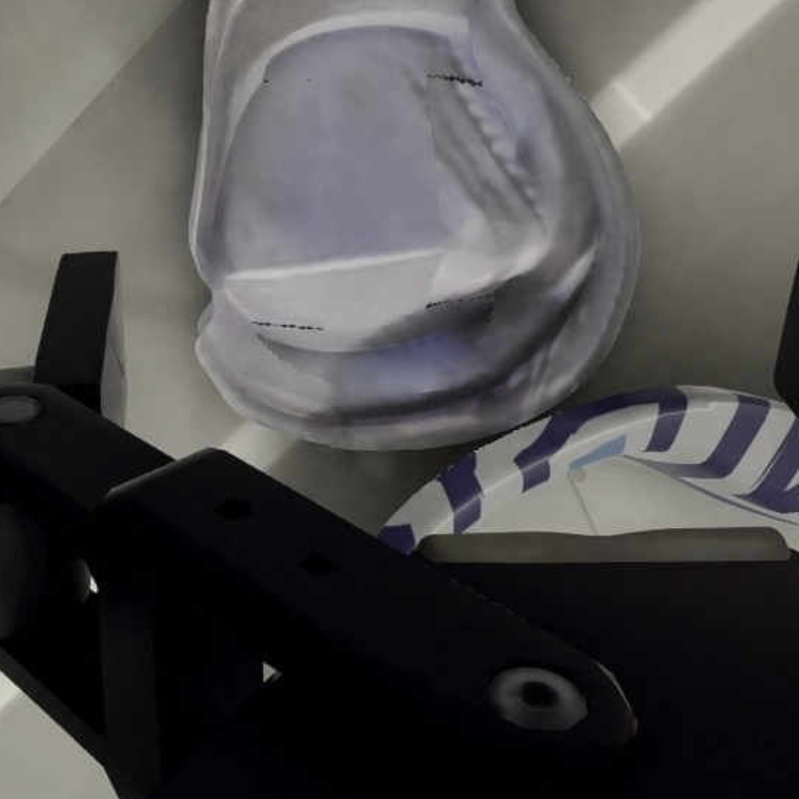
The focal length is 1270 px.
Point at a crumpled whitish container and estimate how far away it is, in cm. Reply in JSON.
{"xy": [286, 190], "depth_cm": 20.1}
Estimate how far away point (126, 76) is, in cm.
20.7
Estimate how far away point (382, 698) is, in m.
0.078
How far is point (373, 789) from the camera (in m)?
0.079
